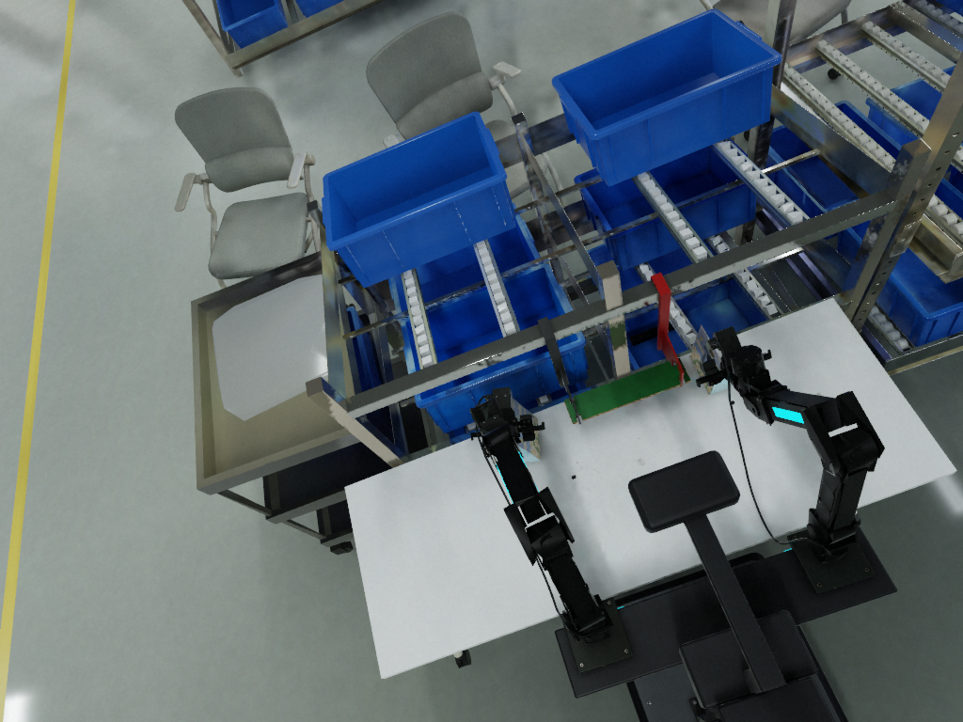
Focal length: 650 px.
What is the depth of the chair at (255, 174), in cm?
278.2
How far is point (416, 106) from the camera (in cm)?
262.8
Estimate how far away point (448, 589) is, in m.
1.60
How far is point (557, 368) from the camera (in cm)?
158.5
